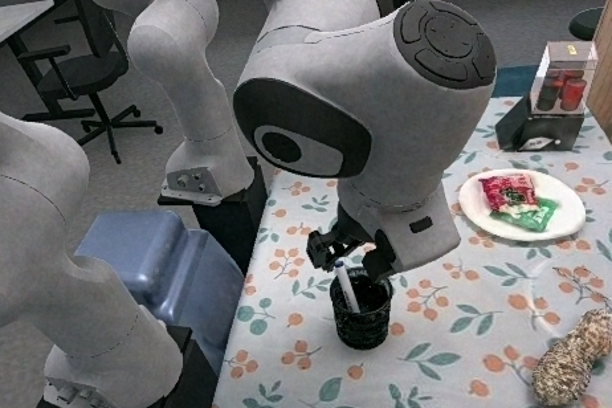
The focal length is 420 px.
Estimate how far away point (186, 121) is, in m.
0.83
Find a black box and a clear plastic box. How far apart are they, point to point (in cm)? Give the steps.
Black box: at (521, 119), depth ≈ 88.5 cm
Clear plastic box: at (564, 84), depth ≈ 81.0 cm
Gap in the image plane ≈ 6.1 cm
Depth gap = 88.5 - 81.0 = 7.5 cm
Distance = sqrt(gap in the image plane^2 + depth gap^2) = sqrt(6.1^2 + 7.5^2) = 9.7 cm
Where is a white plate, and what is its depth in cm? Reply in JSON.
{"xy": [547, 188], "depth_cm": 81.6}
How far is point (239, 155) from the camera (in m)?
0.92
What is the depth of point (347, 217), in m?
0.42
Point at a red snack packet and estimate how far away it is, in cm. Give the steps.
Position in the image: (510, 195)
Edge pixels: (486, 196), (535, 192)
Apparent size = sqrt((535 - 486)^2 + (196 - 192)^2) = 49 px
Real size ≈ 8.9 cm
Depth = focal length * real size / apparent size = 420 * 8.9 / 49 = 76.3 cm
